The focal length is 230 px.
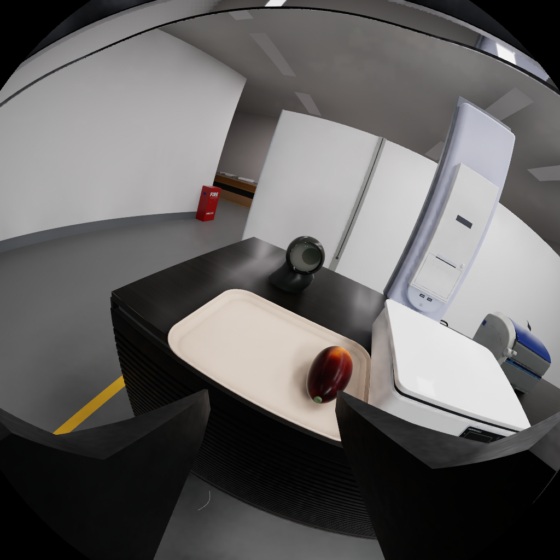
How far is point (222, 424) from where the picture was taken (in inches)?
14.99

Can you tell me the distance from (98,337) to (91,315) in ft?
0.79

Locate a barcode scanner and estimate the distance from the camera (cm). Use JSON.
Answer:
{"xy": [292, 276], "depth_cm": 59.7}

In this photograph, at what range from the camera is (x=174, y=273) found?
0.51 meters

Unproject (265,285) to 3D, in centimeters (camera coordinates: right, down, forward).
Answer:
(-3.8, 1.4, 60.7)

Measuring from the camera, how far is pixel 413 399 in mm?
253

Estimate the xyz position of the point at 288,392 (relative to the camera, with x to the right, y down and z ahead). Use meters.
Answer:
(0.013, 0.168, 0.320)

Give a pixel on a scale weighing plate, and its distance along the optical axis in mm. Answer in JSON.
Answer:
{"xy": [430, 371], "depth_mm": 295}

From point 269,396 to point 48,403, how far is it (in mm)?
1326

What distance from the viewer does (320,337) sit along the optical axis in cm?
47.1

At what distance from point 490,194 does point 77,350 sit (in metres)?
2.15

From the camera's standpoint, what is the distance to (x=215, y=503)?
0.65 meters

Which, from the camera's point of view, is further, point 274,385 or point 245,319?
point 245,319

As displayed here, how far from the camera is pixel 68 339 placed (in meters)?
1.04

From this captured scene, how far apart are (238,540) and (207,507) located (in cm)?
20.1

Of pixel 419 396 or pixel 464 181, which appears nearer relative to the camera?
pixel 419 396

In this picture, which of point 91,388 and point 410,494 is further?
point 91,388

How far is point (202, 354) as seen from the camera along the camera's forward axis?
332mm

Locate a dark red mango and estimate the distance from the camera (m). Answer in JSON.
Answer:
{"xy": [334, 374], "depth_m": 0.302}

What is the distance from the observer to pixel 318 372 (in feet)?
1.02

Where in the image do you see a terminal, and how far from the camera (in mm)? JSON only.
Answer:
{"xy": [442, 217], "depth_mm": 608}
